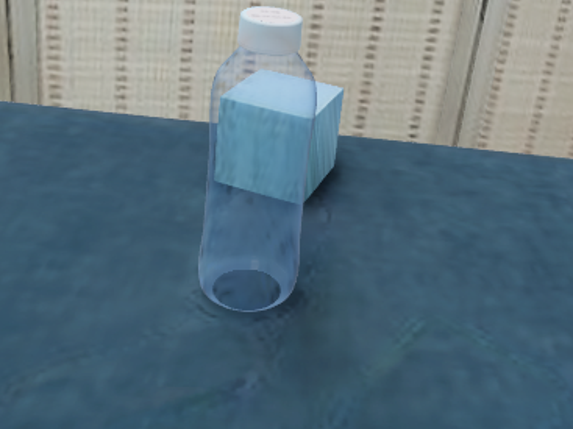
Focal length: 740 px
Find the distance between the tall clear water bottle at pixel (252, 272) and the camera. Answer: 0.403m
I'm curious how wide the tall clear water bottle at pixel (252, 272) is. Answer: 0.052m
